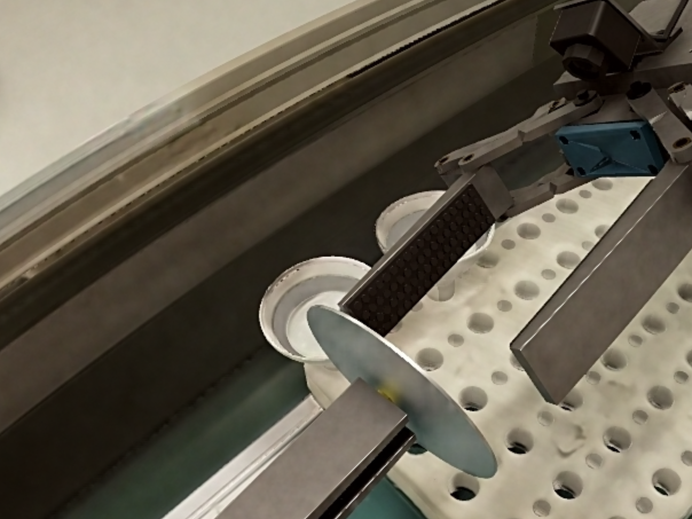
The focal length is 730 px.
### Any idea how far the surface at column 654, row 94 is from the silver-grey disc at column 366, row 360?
~13.8 cm

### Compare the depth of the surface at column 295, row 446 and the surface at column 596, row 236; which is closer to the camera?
the surface at column 295, row 446

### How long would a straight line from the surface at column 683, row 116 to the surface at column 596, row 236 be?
~61.4 cm

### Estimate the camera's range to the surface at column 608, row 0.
~23.9 cm

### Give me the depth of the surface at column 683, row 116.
~22.8 cm

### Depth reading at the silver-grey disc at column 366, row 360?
~22.1 cm

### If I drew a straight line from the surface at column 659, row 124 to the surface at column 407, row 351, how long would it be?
~51.8 cm

